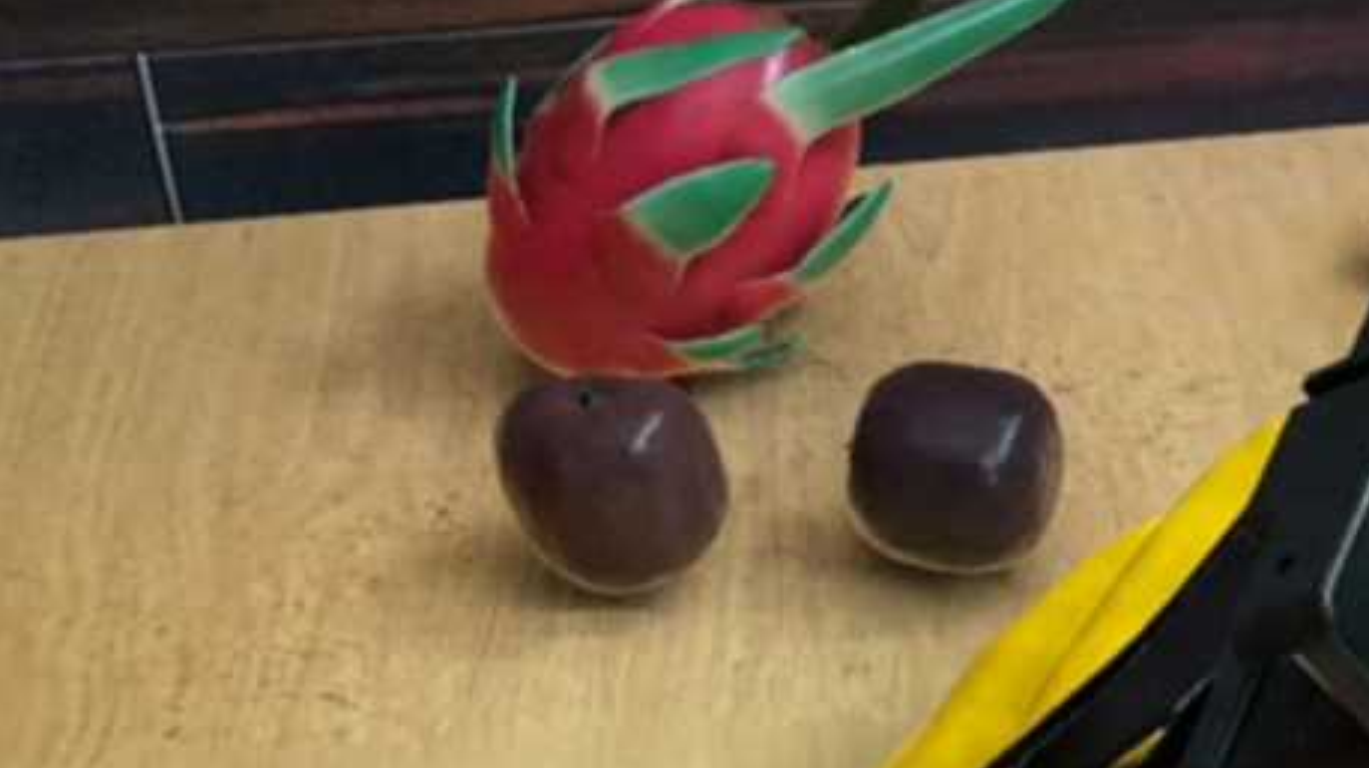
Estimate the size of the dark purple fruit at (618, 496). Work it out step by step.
True size ~ 6.0 cm
Endpoints: (577, 373), (648, 585)
Size in pixels = sqrt((648 - 577)**2 + (585 - 373)**2) = 224 px
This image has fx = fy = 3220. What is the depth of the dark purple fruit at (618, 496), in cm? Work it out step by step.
Depth = focal length * true size / size in pixels = 3220 * 6.0 / 224 = 86.2 cm
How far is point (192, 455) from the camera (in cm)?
95.5
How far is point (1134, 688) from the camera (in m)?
0.40
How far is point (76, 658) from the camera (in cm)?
87.5
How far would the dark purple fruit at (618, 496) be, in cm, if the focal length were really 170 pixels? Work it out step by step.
Depth = focal length * true size / size in pixels = 170 * 6.0 / 224 = 4.6 cm
